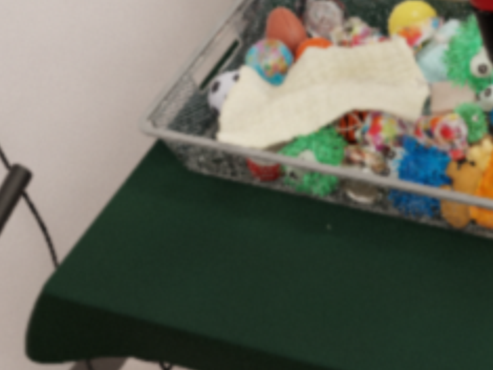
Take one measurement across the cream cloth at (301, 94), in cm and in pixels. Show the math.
Physical size: about 23.2 cm
Opposite edges: (222, 109), (421, 73)
Size in the image = sqrt((421 - 222)^2 + (109 - 73)^2) = 202 px
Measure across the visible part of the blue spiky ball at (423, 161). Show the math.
Physical size: about 6.6 cm
Opposite edges: (388, 154), (446, 167)
Size in the image = sqrt((446 - 388)^2 + (167 - 154)^2) = 59 px
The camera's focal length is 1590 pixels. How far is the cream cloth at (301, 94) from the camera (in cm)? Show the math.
Distance = focal length * physical size / size in the image = 1590 * 23.2 / 202 = 182.6 cm
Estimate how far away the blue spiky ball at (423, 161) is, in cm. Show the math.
Distance = focal length * physical size / size in the image = 1590 * 6.6 / 59 = 177.9 cm
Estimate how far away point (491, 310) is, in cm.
162.2
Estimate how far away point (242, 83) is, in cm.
184.8
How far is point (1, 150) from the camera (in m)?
2.256
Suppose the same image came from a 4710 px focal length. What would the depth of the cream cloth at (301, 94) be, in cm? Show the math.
Distance = focal length * physical size / size in the image = 4710 * 23.2 / 202 = 541.0 cm
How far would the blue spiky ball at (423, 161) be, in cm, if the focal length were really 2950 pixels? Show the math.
Distance = focal length * physical size / size in the image = 2950 * 6.6 / 59 = 330.0 cm
